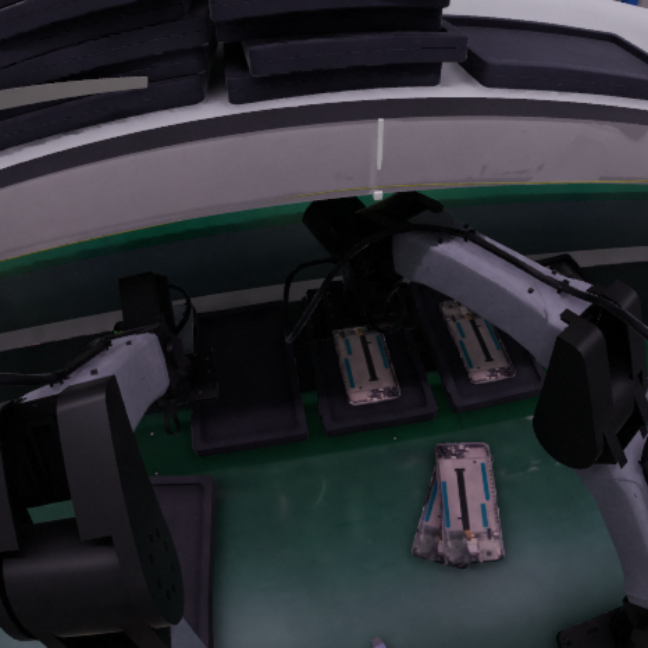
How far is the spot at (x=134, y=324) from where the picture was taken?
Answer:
~47.4 cm.
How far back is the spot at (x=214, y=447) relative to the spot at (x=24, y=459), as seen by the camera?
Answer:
~42.1 cm.
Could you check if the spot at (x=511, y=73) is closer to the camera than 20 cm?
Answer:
No.
